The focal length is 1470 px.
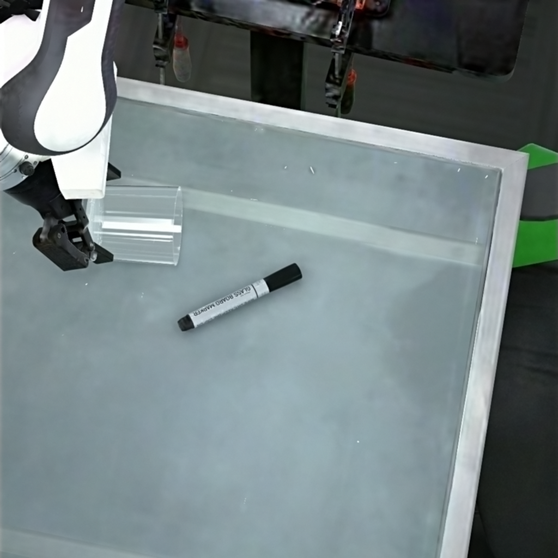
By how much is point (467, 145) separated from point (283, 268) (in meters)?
0.253

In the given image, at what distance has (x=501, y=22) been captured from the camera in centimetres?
166.4

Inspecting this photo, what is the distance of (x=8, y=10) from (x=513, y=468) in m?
1.102

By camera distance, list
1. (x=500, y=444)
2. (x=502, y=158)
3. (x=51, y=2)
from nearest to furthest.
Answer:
(x=51, y=2) → (x=502, y=158) → (x=500, y=444)

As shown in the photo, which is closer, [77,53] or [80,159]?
[77,53]

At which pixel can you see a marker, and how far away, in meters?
(188, 321), 1.478 meters

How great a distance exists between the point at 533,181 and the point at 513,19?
1.292 ft

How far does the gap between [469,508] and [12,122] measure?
0.581 metres

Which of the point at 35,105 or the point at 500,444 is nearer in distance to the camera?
the point at 35,105

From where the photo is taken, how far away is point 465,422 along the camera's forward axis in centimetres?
145.5

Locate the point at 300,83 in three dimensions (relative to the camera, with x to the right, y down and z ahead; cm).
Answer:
(2.8, -25.4, 189.8)

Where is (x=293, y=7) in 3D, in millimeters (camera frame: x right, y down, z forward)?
(17, -309, 1669)

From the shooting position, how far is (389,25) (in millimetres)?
1660

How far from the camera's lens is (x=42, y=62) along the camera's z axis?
45.51 inches

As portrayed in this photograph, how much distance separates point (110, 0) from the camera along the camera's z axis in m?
1.150

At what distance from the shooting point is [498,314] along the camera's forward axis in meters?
1.503

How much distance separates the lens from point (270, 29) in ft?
5.451

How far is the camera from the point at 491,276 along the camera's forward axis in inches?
59.87
